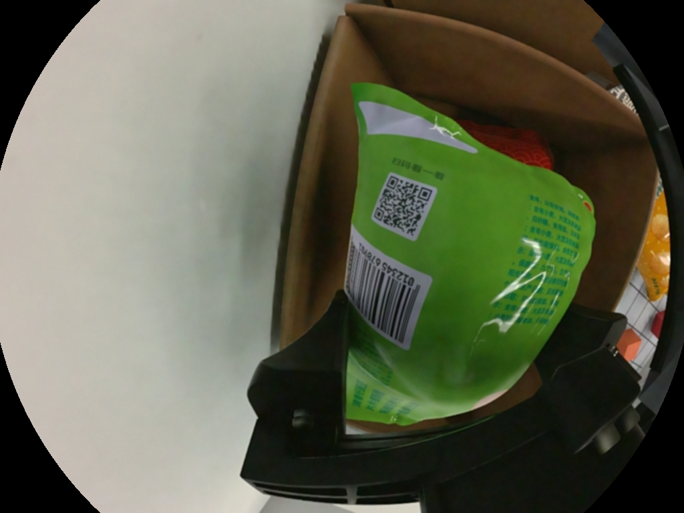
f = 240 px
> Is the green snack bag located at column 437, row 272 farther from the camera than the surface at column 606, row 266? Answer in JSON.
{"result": false}
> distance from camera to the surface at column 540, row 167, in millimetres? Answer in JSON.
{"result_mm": 76}
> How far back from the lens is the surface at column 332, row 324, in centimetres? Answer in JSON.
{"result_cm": 8.2}
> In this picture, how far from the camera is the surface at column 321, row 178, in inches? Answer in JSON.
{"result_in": 5.6}
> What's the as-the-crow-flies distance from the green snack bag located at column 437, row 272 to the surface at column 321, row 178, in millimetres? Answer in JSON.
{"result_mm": 99}
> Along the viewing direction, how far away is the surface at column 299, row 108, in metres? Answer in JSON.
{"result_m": 0.131}
